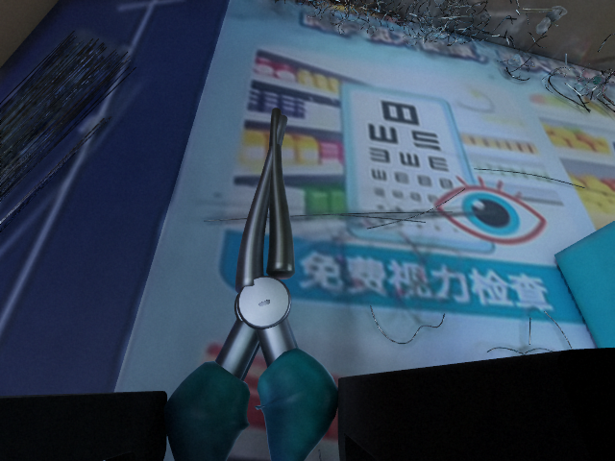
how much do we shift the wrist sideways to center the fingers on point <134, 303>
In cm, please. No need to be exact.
Left by 8 cm
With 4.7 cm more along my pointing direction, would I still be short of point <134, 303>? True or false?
True
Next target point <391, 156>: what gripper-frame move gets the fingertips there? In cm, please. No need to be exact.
Right by 8 cm, up by 11 cm and forward by 19 cm
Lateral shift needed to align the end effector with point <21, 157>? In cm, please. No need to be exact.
Left by 16 cm
